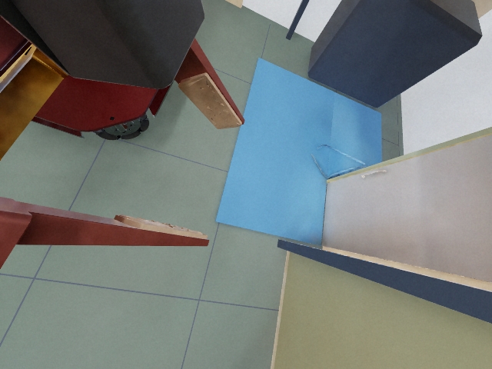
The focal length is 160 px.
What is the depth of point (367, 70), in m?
0.992
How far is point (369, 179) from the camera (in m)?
0.720
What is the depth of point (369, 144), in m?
1.143
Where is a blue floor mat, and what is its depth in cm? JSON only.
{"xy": [272, 186], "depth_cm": 88.3}
